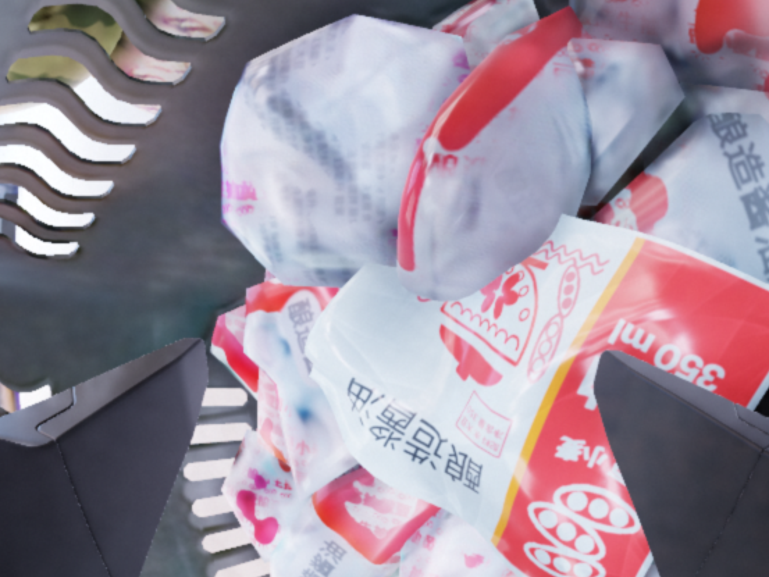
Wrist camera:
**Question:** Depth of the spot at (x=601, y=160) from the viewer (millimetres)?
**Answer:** Roughly 157 mm

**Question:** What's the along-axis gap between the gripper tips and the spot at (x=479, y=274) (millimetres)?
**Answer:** Roughly 50 mm

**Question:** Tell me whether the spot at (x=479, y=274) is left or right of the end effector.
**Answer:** Right

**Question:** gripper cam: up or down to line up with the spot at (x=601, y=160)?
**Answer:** Up

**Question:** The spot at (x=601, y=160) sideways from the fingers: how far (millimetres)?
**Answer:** 68 mm right

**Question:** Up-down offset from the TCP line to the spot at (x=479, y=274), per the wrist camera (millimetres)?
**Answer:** 4 mm up

